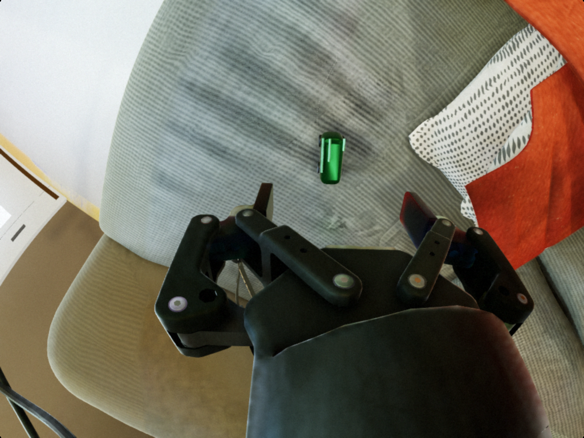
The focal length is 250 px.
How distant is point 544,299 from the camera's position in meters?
0.253

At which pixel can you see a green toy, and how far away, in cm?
[331, 144], 24.7 cm

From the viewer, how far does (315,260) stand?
80mm

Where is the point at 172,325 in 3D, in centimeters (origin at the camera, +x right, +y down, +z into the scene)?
(-3.6, 3.2, 6.5)

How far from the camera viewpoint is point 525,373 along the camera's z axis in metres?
0.027

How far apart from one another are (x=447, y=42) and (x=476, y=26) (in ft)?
0.168

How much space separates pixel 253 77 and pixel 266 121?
0.170 ft

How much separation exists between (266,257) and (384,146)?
23.8cm

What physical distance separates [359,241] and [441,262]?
297mm

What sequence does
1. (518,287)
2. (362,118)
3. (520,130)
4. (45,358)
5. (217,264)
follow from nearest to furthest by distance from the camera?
(518,287), (217,264), (520,130), (362,118), (45,358)

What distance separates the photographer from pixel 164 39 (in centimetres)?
19.8

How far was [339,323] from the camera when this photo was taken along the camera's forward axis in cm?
6.7

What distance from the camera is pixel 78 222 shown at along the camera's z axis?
0.989m

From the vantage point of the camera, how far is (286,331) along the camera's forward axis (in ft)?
0.211

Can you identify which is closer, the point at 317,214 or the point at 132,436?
the point at 317,214

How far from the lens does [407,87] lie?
230mm

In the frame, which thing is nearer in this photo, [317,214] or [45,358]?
[317,214]

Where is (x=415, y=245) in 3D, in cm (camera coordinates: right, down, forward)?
(7.3, 1.6, 13.5)
